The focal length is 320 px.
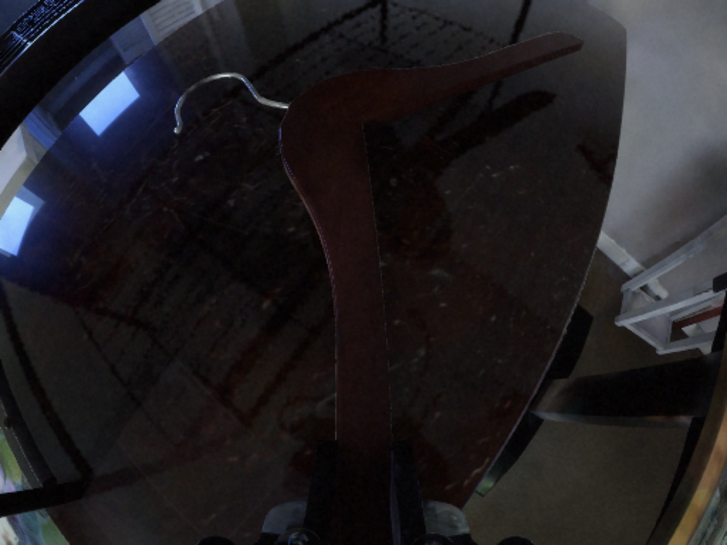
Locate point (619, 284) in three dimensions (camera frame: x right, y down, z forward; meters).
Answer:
(0.980, 0.046, 0.970)

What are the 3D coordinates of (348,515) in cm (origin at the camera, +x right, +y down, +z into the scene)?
(-0.5, 8.1, 8.7)

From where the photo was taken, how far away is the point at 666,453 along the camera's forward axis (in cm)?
73.5

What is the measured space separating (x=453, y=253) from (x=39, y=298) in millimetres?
308

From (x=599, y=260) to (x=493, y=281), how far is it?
1178 millimetres

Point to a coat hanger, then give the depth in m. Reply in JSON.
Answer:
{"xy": [340, 158], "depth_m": 0.135}

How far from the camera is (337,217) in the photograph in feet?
0.410

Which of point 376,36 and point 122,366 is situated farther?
point 376,36

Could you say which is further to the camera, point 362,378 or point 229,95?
point 229,95

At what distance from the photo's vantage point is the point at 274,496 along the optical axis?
0.130m

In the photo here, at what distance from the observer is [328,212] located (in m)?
0.126

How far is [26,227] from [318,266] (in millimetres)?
302

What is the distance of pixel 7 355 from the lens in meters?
0.148

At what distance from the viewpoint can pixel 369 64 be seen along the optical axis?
0.224 metres

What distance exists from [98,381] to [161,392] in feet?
0.176

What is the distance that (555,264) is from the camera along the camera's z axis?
0.548 ft

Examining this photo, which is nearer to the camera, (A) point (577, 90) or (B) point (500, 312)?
(B) point (500, 312)

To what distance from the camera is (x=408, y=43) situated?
0.236 metres
